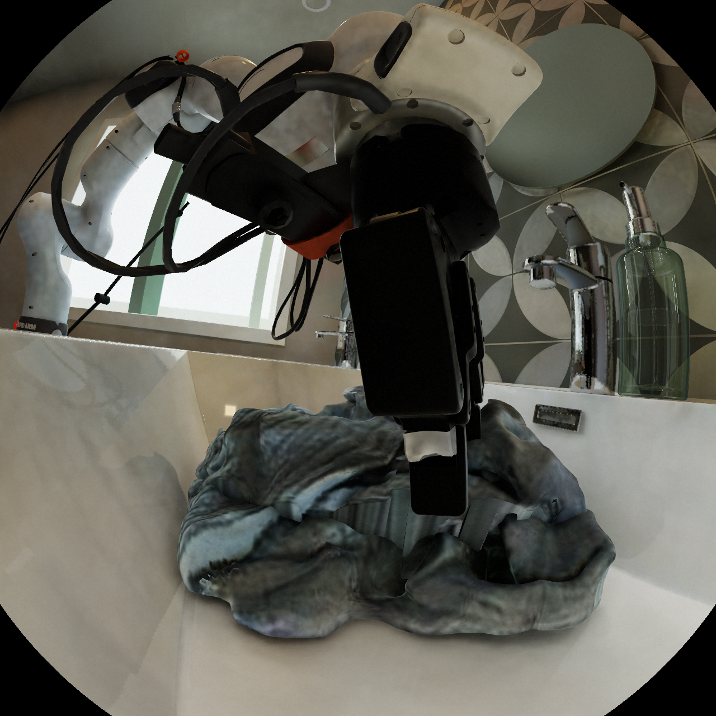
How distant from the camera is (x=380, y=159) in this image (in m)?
0.114

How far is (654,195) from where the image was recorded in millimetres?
184

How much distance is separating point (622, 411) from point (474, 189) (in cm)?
18.7

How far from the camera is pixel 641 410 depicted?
140mm

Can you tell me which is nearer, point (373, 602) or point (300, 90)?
point (300, 90)

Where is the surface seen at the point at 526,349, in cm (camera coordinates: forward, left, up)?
(38.7, -24.3, 1.3)

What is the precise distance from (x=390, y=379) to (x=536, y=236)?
43.3 cm

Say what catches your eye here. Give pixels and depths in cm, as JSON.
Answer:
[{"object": "grey cloth", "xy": [328, 542], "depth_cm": 13.3}, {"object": "chrome tap", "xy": [587, 344], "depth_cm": 22.2}, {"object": "green soap dispenser", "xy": [660, 293], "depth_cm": 13.7}]

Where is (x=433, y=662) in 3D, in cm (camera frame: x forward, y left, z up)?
(8.1, -3.4, -13.6)

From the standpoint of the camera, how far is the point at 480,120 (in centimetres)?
11.1

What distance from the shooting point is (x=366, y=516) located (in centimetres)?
13.0

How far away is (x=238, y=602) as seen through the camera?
0.318 ft

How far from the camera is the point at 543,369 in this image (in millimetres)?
353

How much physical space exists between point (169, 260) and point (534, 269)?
9.37 inches

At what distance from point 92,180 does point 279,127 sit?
0.492 meters

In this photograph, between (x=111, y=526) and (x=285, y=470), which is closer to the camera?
(x=111, y=526)

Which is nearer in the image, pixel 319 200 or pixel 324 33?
pixel 319 200

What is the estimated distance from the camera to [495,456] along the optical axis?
0.440 feet
